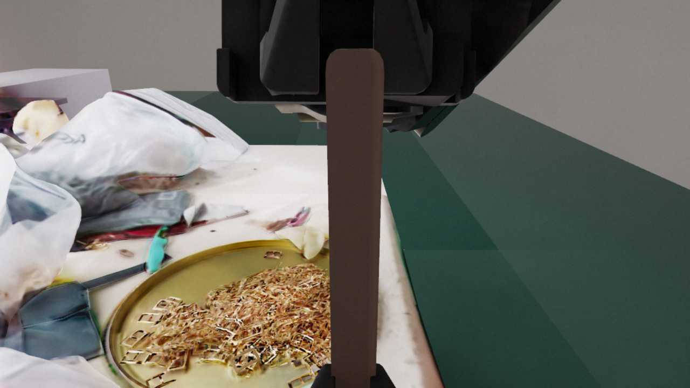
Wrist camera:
How far does the grey fabric at (144, 217) sit from the dark brown strap at (358, 137) (cm)? Just the number. 81.9
How far away from the viewer does the dark red strip at (132, 235) sit (cm)? Just the number. 75.3
Tell me how far into the scene the plastic bag at (133, 132) sits, measured from the camera. (Unit: cm) Just the number. 88.2
